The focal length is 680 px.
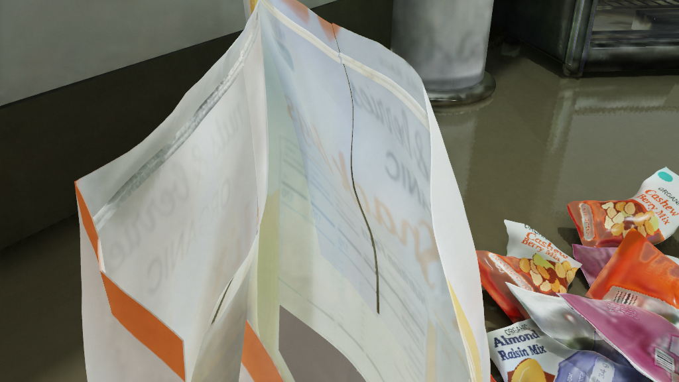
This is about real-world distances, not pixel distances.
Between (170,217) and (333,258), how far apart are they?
5.87 inches

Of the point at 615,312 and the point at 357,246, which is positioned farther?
the point at 615,312

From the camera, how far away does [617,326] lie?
37.7 centimetres

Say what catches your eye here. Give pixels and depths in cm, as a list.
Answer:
- big packet [184,189]: 17.3 cm

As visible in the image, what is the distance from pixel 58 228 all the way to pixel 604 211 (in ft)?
1.505

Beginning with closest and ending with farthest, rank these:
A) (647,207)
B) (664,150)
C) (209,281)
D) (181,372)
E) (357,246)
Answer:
1. (181,372)
2. (209,281)
3. (357,246)
4. (647,207)
5. (664,150)

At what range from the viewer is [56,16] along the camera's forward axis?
1.857 feet

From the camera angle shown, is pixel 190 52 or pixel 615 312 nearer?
pixel 615 312

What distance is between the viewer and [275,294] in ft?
1.193

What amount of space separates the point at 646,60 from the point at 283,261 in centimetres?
82.9

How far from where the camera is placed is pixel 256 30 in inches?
9.14

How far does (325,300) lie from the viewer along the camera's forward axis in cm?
33.2

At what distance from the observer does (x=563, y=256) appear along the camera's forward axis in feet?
1.717

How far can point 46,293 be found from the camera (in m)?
0.500

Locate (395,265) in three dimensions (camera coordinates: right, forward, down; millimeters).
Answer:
(21, 250, 27)

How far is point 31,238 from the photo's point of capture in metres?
0.564

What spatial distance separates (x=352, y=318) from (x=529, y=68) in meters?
0.795

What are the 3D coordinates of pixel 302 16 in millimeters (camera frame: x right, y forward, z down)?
(-12, 228, -58)
